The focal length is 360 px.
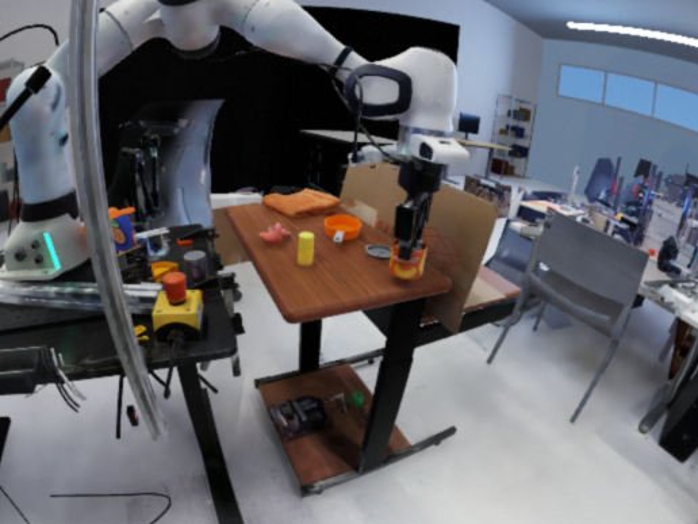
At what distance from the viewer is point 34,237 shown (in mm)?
474

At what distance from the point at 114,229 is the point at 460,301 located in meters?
0.70

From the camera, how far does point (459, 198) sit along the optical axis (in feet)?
2.38

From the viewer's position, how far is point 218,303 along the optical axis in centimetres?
62.0

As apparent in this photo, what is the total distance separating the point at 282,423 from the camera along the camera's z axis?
3.508 ft

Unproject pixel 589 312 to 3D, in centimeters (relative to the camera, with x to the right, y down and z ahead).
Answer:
(91.3, 18.1, 112.7)

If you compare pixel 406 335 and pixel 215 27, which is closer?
pixel 215 27

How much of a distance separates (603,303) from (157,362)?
5.475 feet

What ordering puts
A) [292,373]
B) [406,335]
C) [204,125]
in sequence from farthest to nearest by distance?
[292,373], [204,125], [406,335]

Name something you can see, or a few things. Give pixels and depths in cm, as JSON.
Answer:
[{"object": "yellow emergency stop box", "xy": [187, 316], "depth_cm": 49.3}, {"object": "orange folded towel", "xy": [296, 205], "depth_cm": 99.1}, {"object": "chair", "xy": [576, 282], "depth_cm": 118.5}]

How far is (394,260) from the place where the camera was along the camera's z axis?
63.3 cm

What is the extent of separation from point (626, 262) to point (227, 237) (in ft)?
7.07

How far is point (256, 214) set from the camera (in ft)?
3.13

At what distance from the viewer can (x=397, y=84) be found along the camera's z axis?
483 millimetres

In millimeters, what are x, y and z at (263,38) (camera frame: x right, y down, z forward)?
(-141, -386, 515)

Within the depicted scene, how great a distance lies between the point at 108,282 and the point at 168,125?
28.05 inches

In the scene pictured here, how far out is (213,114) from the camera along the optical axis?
46.84 inches

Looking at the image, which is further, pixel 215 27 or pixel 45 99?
pixel 215 27
